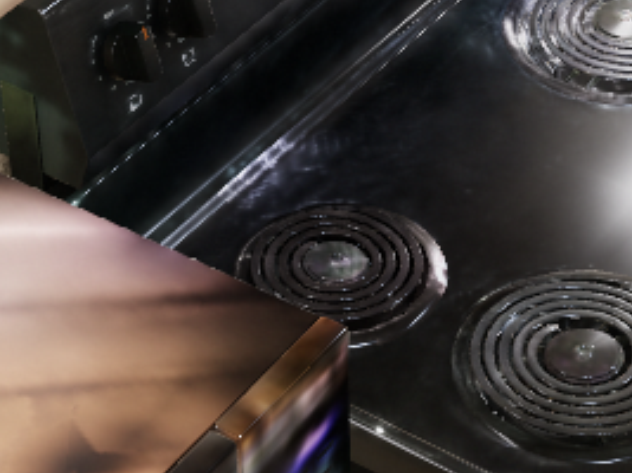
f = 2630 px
(1) how far away is the stove coil at pixel (339, 268) from the camera in this shot
Solution: 2.26 meters.
(2) How far does the stove knob at pixel (183, 15) lie from the point of view of this shot?
Solution: 2.19 meters.
(3) please estimate depth for the surface at (365, 3)
Solution: 2.49 meters.
